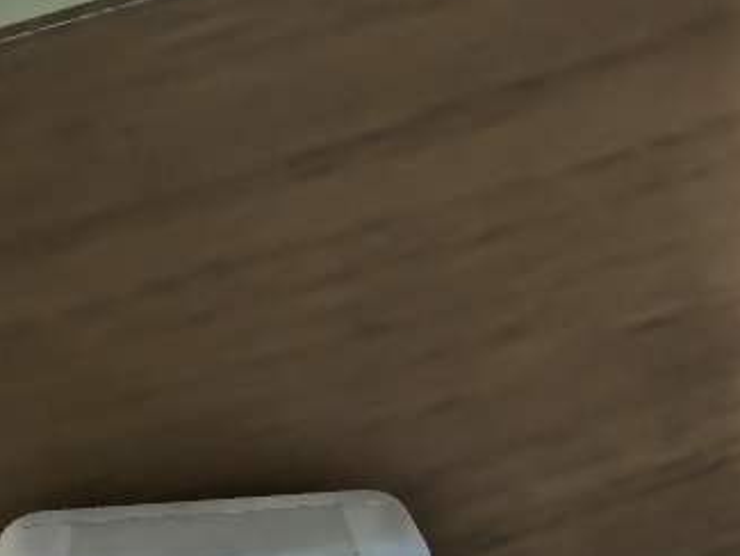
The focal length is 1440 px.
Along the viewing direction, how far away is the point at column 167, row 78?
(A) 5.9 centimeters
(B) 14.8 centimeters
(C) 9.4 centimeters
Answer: B
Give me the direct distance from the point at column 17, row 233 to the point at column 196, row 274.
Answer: 1.9 centimeters
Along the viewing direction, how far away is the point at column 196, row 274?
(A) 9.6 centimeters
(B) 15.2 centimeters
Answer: B
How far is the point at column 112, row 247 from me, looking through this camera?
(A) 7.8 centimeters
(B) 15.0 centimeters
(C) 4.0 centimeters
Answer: B
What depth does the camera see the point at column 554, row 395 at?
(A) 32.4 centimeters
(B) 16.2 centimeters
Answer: B
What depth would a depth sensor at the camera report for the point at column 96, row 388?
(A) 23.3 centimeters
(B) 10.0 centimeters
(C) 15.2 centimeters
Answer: C
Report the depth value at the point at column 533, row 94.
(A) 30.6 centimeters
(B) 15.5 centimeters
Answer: B
